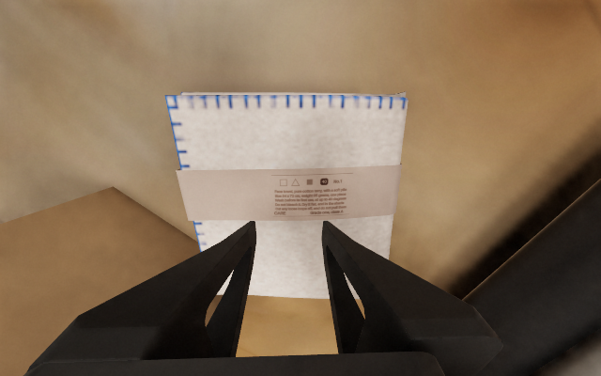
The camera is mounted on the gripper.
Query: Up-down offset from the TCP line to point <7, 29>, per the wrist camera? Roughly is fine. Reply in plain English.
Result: For the arm to point straight at point <7, 29>, its up/down shift in the gripper's own frame is 0.13 m up.
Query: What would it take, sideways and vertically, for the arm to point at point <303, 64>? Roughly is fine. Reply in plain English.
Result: You point straight at point <303, 64> after moving 0.02 m to the right and 0.10 m up.
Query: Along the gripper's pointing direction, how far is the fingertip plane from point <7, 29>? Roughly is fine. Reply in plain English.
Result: The axial distance from the jaws to point <7, 29> is 0.15 m.
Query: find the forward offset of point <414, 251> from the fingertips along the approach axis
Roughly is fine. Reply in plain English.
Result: The axial distance from the jaws to point <414, 251> is 0.10 m.
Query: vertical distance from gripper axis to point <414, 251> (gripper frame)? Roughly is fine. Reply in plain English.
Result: In the gripper frame, the vertical correction needed to align with point <414, 251> is 0.13 m down.
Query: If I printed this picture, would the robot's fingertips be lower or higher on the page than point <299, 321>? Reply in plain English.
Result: In the picture, the robot's fingertips appear higher than point <299, 321>.
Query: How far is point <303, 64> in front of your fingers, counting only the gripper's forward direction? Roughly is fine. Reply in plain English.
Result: Looking down the gripper's axis, the fingertips are behind point <303, 64> by 0.14 m.
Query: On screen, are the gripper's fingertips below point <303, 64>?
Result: Yes.
